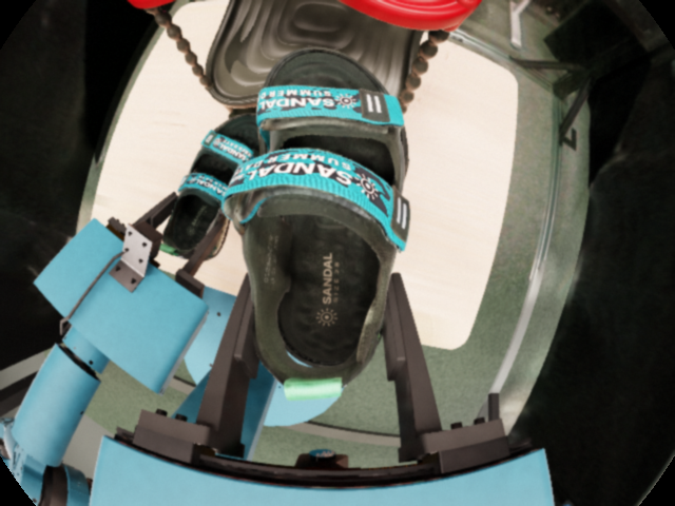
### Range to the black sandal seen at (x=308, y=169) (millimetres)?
80

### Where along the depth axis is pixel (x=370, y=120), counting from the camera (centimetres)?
10.7

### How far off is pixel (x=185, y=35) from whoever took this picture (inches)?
15.2

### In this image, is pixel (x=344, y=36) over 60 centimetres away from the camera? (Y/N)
N.

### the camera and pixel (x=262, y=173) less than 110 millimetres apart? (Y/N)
Y.

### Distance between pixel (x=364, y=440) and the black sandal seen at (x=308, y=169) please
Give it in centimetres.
134.2

